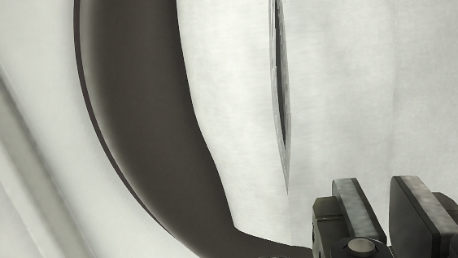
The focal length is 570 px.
the surface at (38, 215) fingertip range - 21.5 cm
the surface at (309, 236) separation from fingertips - 8.2 cm
the surface at (259, 204) offset left or right of the gripper - left 3.0 cm
the surface at (259, 204) depth value - 23.7 cm
